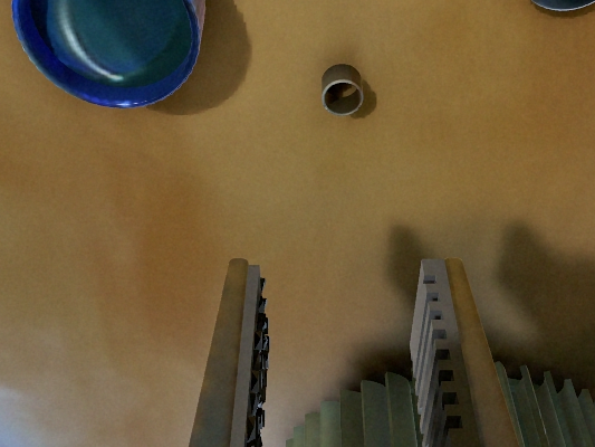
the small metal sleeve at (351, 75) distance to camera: 0.179 m
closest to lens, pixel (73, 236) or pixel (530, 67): pixel (530, 67)
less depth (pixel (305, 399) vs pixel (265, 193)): pixel (265, 193)
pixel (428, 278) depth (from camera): 0.121 m
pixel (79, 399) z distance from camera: 0.286 m
